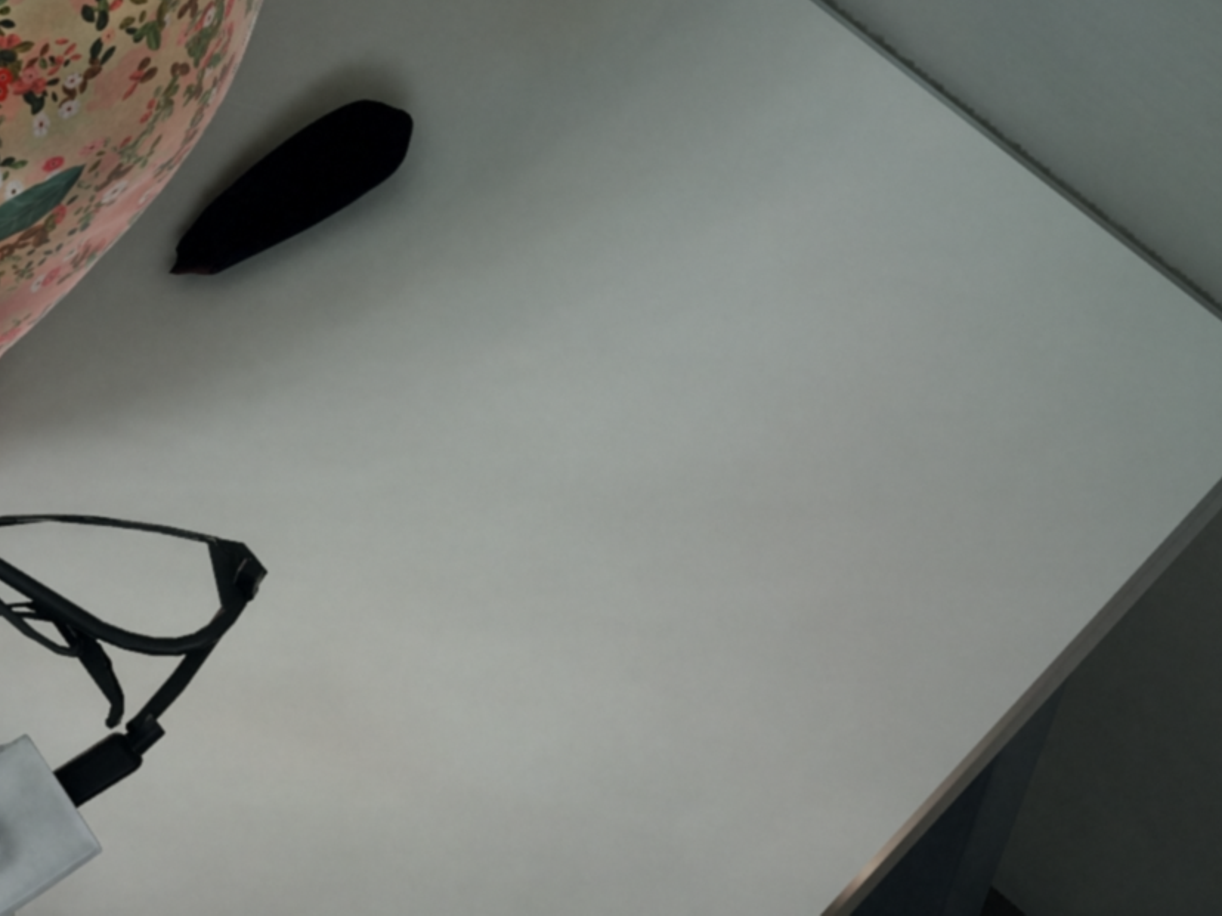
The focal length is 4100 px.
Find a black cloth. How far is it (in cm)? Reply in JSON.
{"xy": [361, 152], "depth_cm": 166.4}
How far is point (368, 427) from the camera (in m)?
1.645
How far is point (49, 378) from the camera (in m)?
1.654
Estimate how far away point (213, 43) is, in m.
1.509
